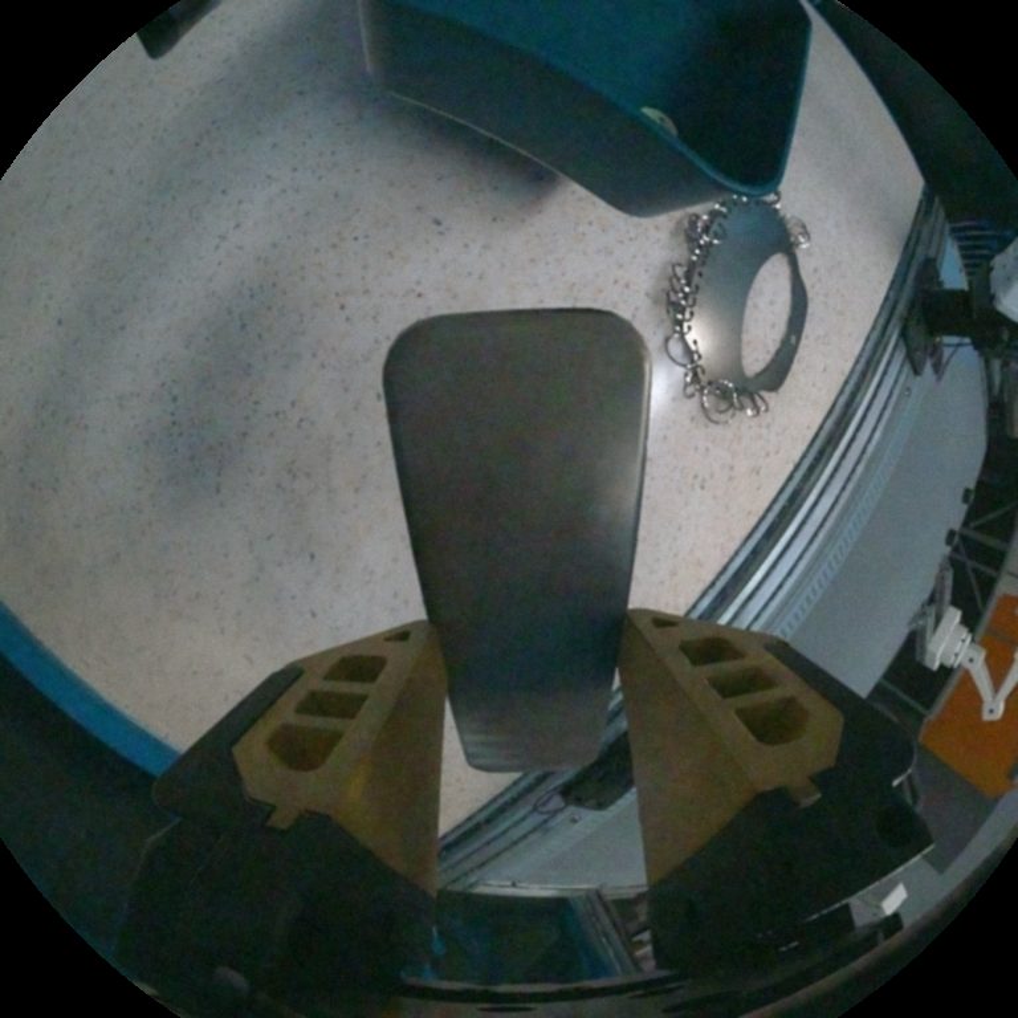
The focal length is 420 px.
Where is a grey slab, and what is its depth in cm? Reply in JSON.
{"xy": [566, 399], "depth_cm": 6.3}
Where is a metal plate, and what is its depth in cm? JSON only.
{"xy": [711, 298], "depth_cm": 21.7}
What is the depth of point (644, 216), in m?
0.138
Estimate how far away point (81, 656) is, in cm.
17.3
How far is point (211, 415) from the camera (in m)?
0.171
